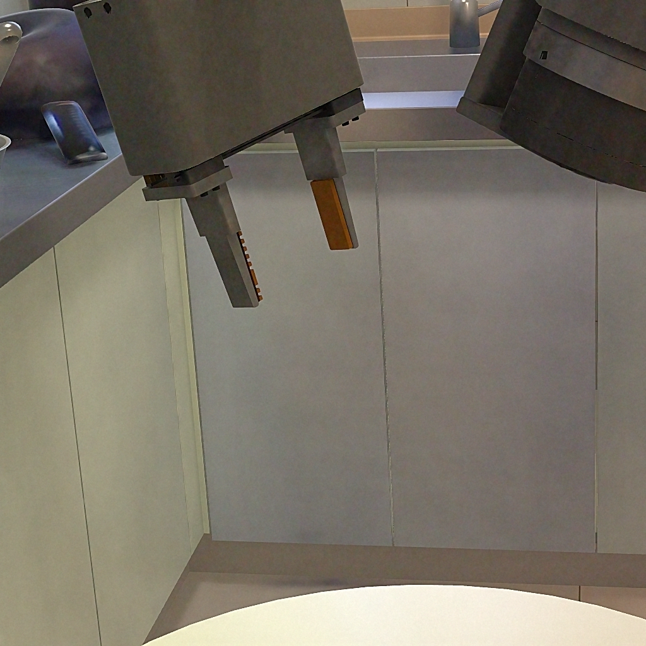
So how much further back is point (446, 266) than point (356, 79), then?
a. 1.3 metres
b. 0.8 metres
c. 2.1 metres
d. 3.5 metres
a

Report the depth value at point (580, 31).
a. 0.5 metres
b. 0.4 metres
a

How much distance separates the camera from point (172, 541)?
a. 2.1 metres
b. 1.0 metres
a

